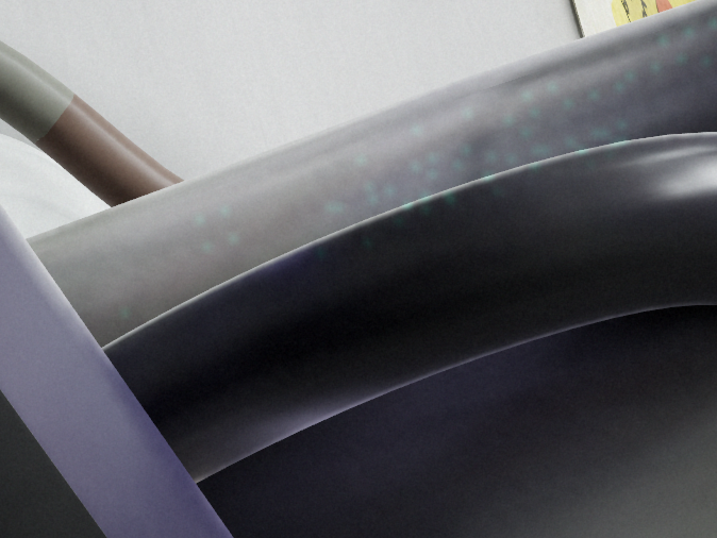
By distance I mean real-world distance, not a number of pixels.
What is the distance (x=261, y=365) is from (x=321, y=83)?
600 millimetres

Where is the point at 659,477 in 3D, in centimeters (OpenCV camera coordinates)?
(3.9, 2.7, 40.8)

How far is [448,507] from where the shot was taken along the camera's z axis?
0.417m

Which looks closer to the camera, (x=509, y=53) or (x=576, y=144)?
(x=576, y=144)

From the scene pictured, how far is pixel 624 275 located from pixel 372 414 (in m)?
0.049

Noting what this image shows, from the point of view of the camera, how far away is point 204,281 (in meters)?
0.448

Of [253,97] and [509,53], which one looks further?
[509,53]

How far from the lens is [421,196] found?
0.440 metres

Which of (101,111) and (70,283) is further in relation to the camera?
(101,111)

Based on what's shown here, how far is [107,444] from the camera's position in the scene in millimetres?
310

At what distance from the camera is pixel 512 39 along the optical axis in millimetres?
1203

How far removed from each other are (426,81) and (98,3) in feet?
0.810

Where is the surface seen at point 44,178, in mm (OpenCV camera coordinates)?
(-75, -22, 750)

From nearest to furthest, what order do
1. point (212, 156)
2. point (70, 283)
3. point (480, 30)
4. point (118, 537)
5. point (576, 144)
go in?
point (118, 537) < point (576, 144) < point (70, 283) < point (212, 156) < point (480, 30)

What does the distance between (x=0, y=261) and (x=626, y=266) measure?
10.9 cm

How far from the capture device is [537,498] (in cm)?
41.3

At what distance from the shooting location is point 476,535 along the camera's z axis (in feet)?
1.364

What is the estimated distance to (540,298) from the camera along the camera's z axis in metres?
0.393

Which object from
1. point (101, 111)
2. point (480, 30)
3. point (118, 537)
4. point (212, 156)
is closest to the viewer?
point (118, 537)

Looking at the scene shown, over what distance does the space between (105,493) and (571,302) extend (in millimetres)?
105

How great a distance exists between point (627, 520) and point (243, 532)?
53 mm

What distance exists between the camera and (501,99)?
451 mm

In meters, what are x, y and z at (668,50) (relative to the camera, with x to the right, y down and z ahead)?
(0.043, -0.030, 0.439)
